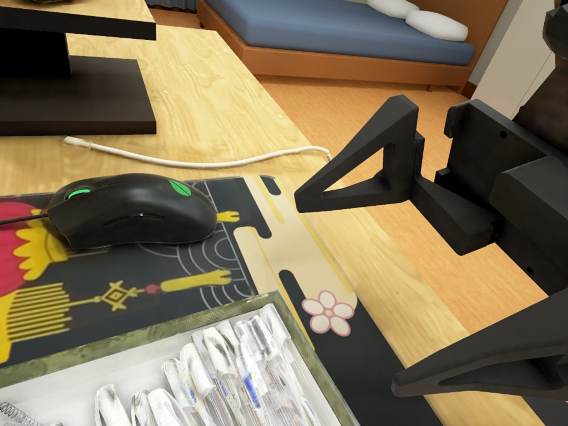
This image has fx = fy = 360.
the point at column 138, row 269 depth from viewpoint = 26.7 centimetres
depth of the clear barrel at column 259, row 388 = 18.8 centimetres
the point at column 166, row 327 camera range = 20.1 centimetres
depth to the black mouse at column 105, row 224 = 26.2 centimetres
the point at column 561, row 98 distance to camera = 14.2 centimetres
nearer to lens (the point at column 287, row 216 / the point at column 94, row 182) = the point at column 94, row 182
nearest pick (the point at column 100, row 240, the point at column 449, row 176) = the point at column 449, row 176
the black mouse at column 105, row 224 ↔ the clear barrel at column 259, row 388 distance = 16.0 centimetres
